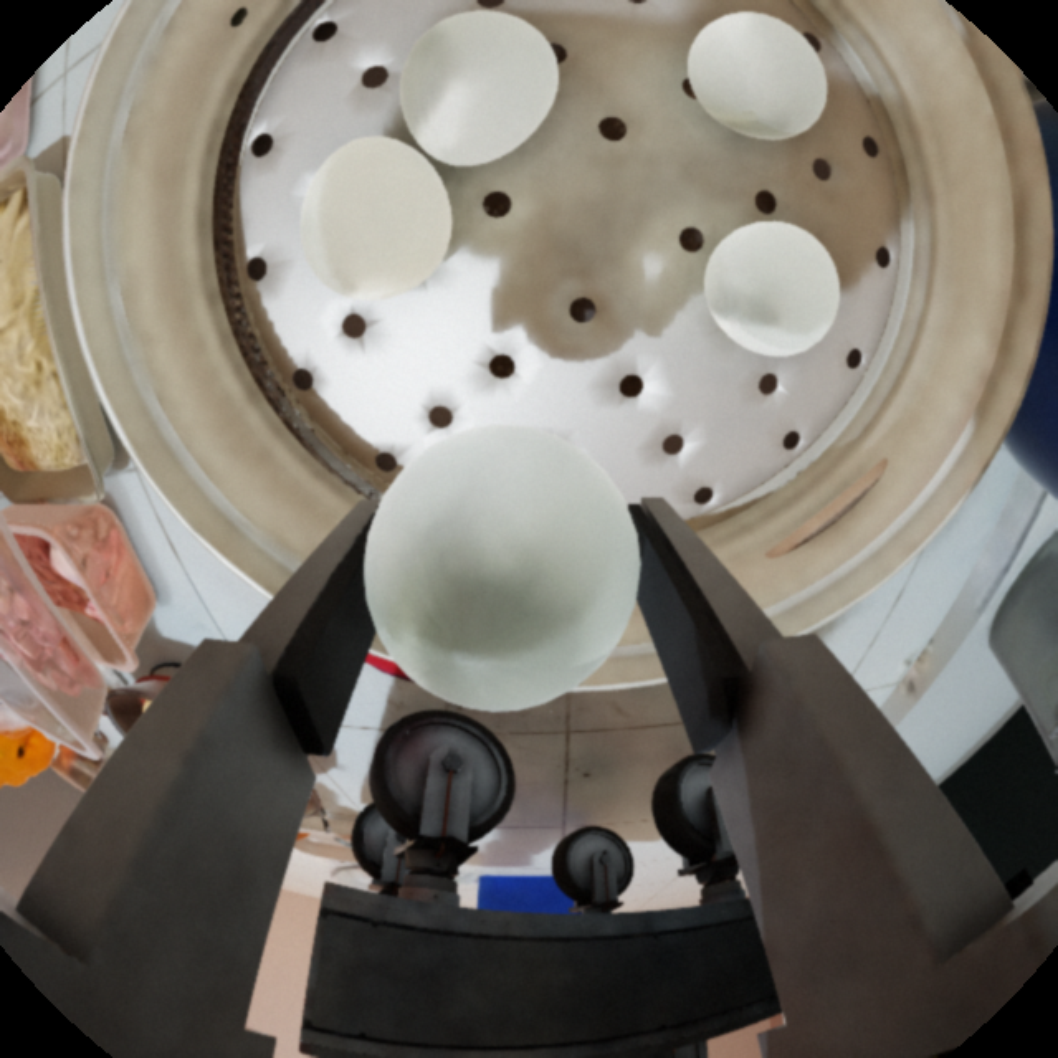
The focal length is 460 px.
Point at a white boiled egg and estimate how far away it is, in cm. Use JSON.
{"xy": [529, 576], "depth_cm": 4.7}
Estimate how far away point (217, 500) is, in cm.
11.4
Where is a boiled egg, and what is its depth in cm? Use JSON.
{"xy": [359, 215], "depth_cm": 8.8}
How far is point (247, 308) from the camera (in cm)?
13.1
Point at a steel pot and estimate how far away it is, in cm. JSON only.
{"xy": [235, 129], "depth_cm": 9.0}
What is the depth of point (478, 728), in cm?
47.2
